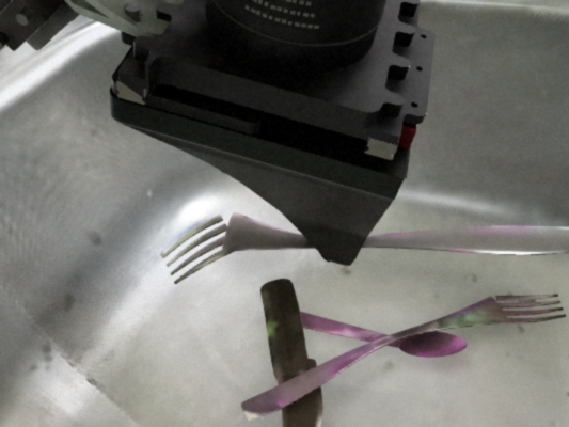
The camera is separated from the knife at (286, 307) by 38.8 cm.
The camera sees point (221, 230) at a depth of 29.4 cm.
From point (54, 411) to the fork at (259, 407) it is 12.2 cm.
